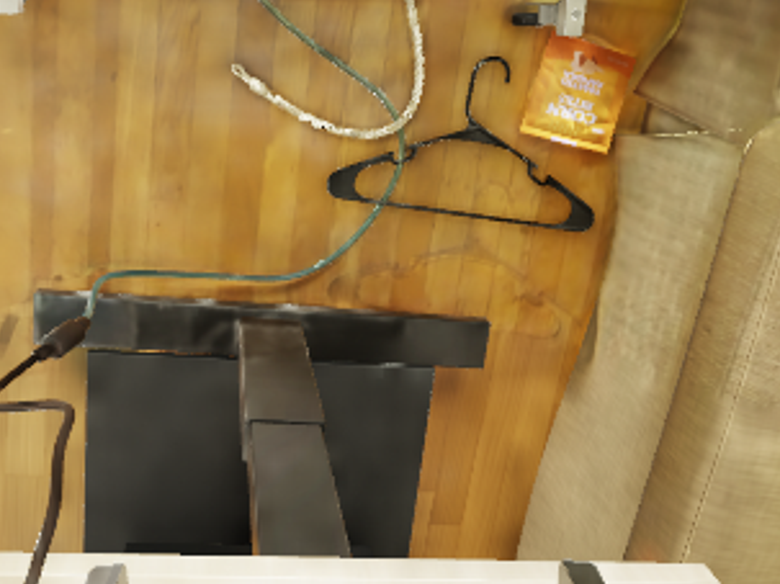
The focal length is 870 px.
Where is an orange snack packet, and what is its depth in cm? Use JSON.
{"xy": [588, 88], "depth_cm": 124.4}
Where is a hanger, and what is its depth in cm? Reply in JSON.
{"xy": [583, 212], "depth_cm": 132.2}
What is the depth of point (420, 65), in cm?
122.0
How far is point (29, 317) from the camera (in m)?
1.271
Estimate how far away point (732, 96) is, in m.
1.059
